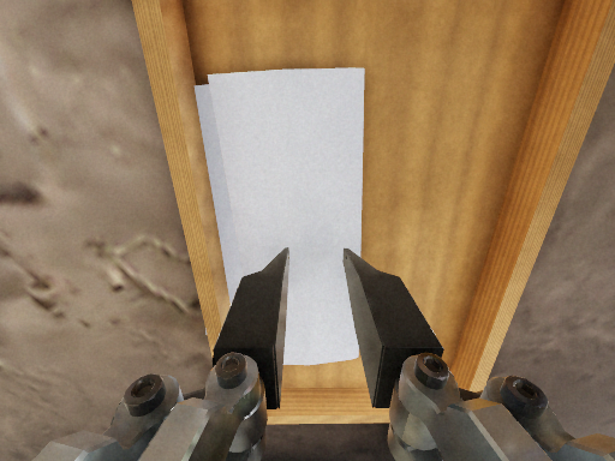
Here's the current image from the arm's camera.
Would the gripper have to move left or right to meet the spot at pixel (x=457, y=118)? right
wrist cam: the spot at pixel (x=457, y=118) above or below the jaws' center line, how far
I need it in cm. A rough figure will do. 6cm up
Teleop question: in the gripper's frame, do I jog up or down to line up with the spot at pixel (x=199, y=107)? up
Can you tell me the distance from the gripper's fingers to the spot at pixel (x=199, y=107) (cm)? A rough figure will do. roughly 8cm
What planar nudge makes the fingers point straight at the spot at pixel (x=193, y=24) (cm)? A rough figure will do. 5cm left; 9cm up
